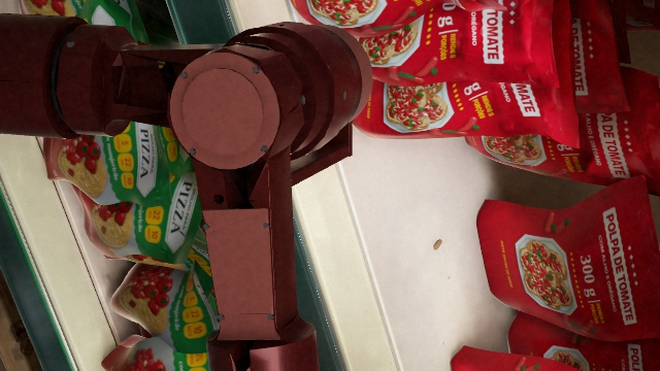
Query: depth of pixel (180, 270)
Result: Pixel (180, 270) sits about 133.8 cm away.
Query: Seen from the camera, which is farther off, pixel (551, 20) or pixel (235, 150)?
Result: Farther: pixel (551, 20)
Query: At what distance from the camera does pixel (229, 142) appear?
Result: Its depth is about 72.5 cm.
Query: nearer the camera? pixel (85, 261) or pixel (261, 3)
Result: Pixel (261, 3) is closer.
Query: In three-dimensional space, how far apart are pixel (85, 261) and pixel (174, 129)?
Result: Roughly 65.3 cm in a straight line.
